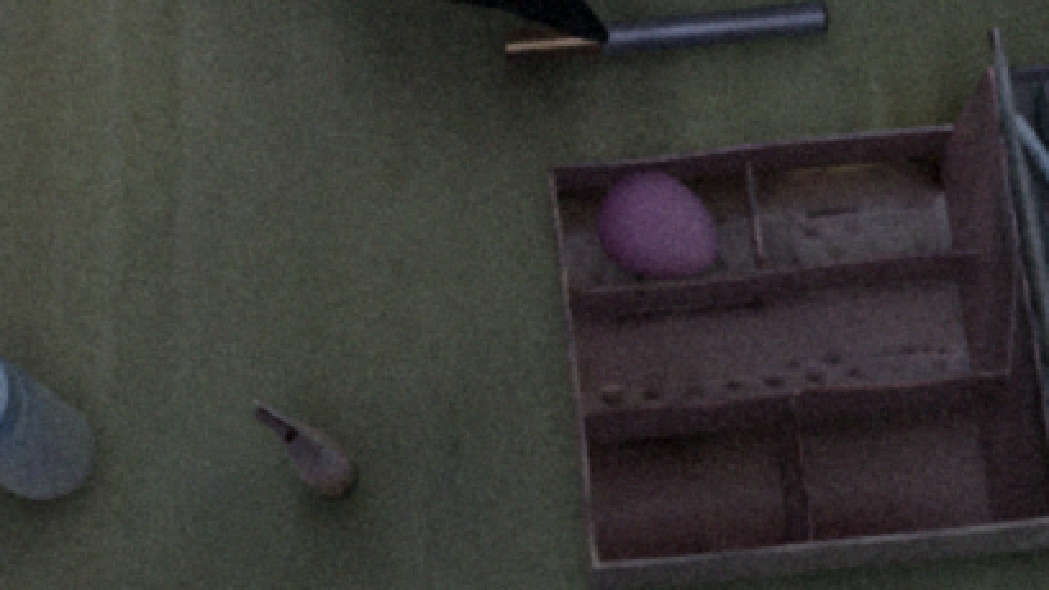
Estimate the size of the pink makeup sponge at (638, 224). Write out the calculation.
Real size ≈ 4.6 cm
Edges: (597, 224), (714, 224)
Size in the image = 714 - 597 = 117 px
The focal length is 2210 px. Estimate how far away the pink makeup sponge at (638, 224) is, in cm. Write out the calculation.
Depth = focal length × real size / size in the image = 2210 × 4.6 / 117 = 86.9 cm
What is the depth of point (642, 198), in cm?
85.4
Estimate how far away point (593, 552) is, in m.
0.751
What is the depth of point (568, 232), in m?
0.891
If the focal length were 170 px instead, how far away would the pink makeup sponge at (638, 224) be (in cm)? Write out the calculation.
Depth = focal length × real size / size in the image = 170 × 4.6 / 117 = 6.7 cm
